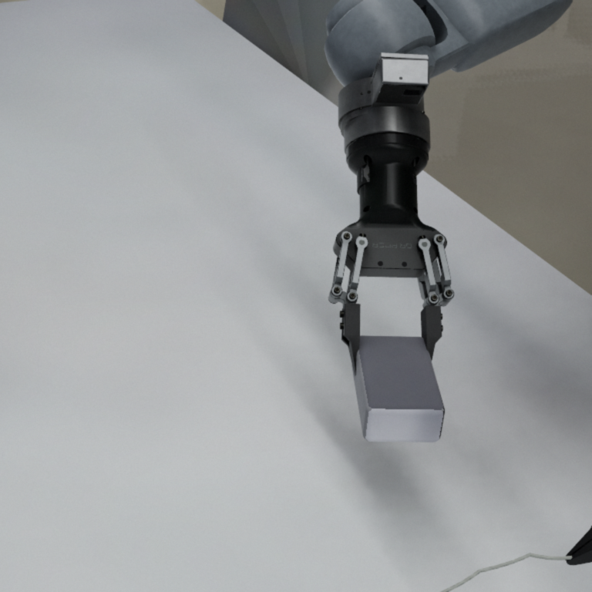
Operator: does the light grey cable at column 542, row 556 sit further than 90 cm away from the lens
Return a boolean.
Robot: False
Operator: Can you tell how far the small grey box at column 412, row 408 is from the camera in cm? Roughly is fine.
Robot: Approx. 75 cm
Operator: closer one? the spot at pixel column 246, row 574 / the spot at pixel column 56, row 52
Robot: The spot at pixel column 246, row 574
